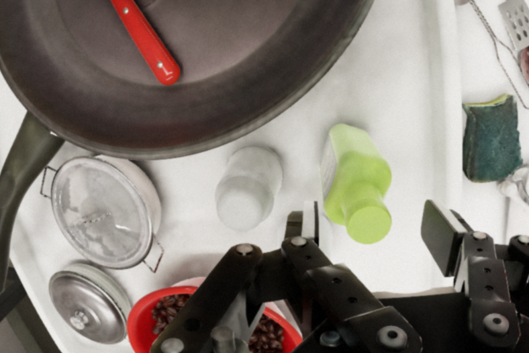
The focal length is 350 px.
How far must the jaws travel forward to reach the level of the red handled utensil located at x=164, y=74?
A: 8.5 cm B: 18.5 cm
A: 8.5 cm
tcp to the round lidded container located at x=71, y=290 along the approach axis, how far
A: 3.4 cm B: 9.4 cm C: 6.7 cm D: 4.8 cm
C: 6.7 cm
Could you tell me how far to the left or right the round lidded container located at x=71, y=290 is from the fingers?
A: 26.0 cm to the right B: 26.0 cm to the left
B: 26.0 cm to the left
What is the forward (approach-axis) distance from the jaw tips to the green bottle located at x=346, y=163, in cm?
1.9 cm.
If I want the fingers aimed exactly at the red handled utensil located at x=164, y=74, how do I shift them without going forward?
A: 13.4 cm to the right, 6.6 cm up B: 13.4 cm to the right, 6.6 cm down C: 13.4 cm to the left, 6.6 cm down D: 13.4 cm to the left, 6.6 cm up
D: 13.4 cm to the left, 6.6 cm up
In the photo, does the green bottle located at x=346, y=163 appear to the left of the hand?
A: No B: Yes
B: Yes
